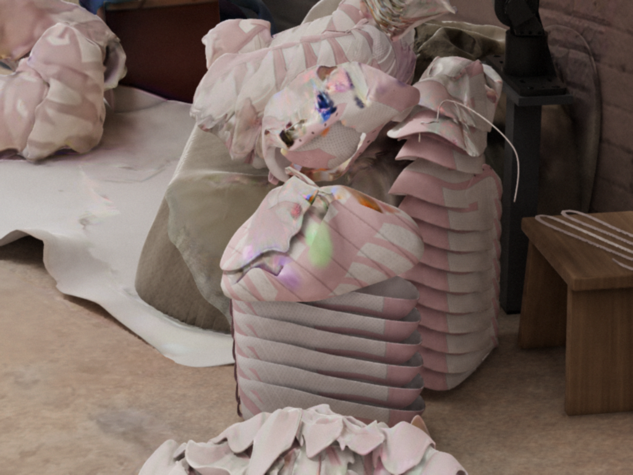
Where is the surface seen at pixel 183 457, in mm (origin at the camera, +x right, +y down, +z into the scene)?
(-152, 253, 2207)

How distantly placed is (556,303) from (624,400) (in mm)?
228

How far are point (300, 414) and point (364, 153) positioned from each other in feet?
2.540

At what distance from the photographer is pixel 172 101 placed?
3834 millimetres

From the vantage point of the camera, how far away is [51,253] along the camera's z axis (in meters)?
3.033

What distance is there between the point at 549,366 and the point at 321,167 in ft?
1.636

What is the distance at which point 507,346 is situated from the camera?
2818 mm

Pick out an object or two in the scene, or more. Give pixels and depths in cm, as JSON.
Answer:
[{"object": "whitish cord", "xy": [584, 231], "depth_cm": 268.4}]

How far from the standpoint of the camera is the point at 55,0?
3680mm

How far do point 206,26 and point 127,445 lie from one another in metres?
1.474

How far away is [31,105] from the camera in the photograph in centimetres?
355.5

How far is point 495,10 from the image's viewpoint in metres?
2.761

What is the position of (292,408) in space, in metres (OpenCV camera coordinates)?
(-0.028, 0.202, 2.275)

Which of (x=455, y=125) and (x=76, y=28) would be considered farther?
(x=76, y=28)

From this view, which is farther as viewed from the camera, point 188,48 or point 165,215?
point 188,48

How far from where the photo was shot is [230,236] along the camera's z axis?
2798 millimetres

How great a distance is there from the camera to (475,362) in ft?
8.919

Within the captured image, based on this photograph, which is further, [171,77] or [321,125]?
[171,77]
